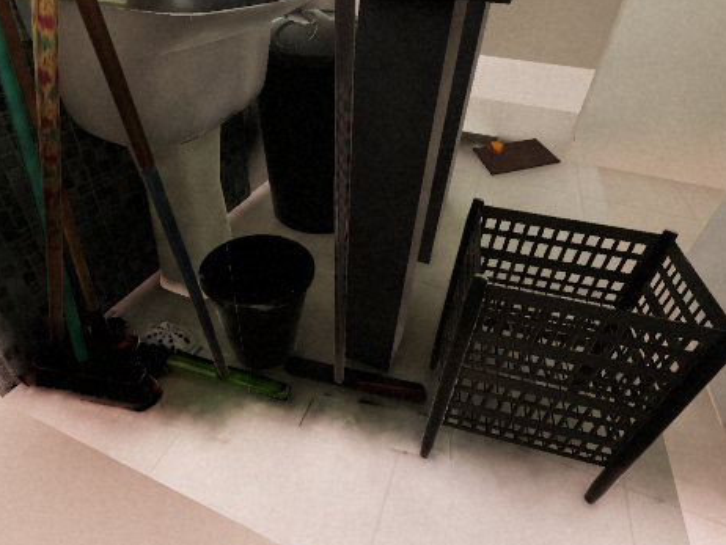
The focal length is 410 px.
The long wooden pole seen at (x=170, y=228) appears at a camera distance of 0.638 m.
In camera coordinates, the floral broom handle seen at (x=49, y=57) has a depth of 0.436 m.
Seen from the camera, of the black basket seen at (x=475, y=285) and the black bucket seen at (x=267, y=291) the further one is the black bucket.
Between the spot at pixel (x=561, y=391) and the spot at pixel (x=396, y=54), the more distant from the lens is the spot at pixel (x=561, y=391).
In the real scene, the floral broom handle seen at (x=49, y=57) and the black bucket seen at (x=267, y=291) are separated by 0.749 m, point to point.
The camera is separated from the spot at pixel (x=291, y=117) by 1.210 m.
Of the spot at pixel (x=293, y=333) and the spot at pixel (x=142, y=160), nearest the camera position is the spot at pixel (x=142, y=160).
In this image, the spot at pixel (x=330, y=14) is behind the spot at pixel (x=390, y=344) by roughly 0.236 m.
